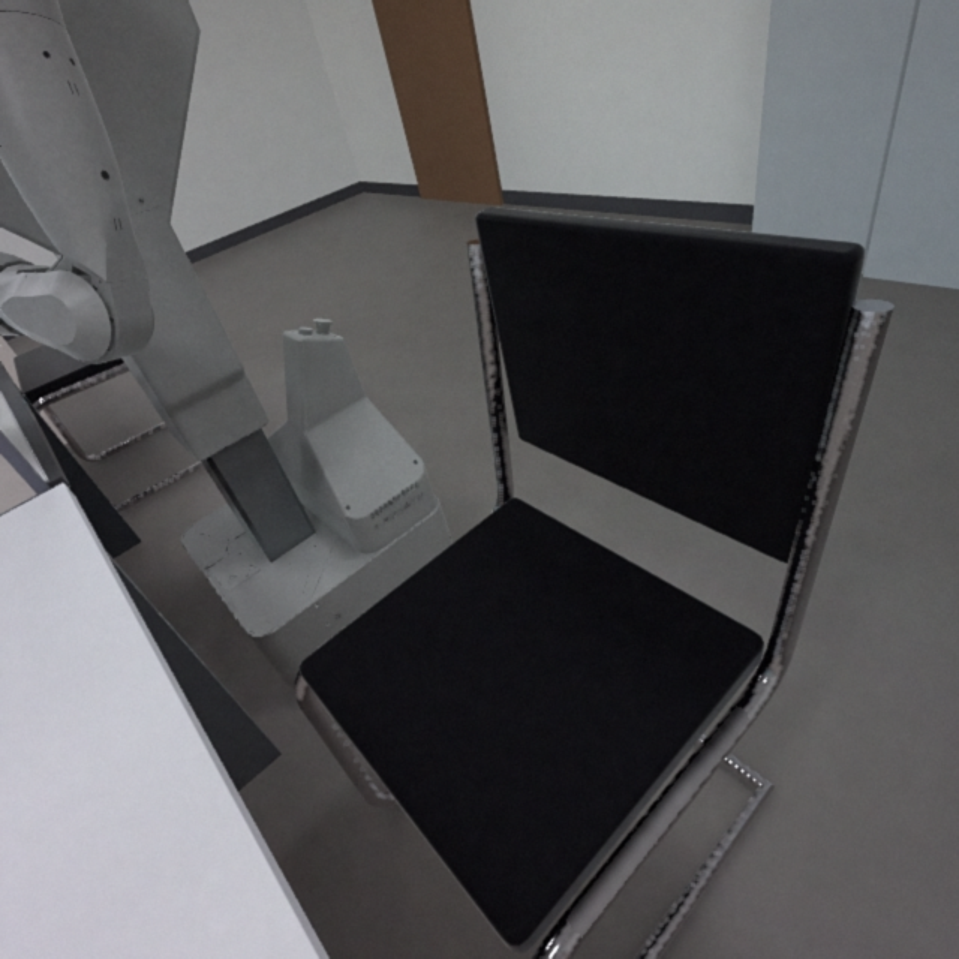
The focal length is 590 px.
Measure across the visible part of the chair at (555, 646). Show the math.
Real span ≈ 65.6 cm
Endpoints: (487, 921), (661, 223)
Span in the image = √((661 − 487)² + (921 − 223)²) = 719 px
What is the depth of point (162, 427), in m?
2.457
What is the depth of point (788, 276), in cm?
46.5
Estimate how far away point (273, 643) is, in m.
1.187
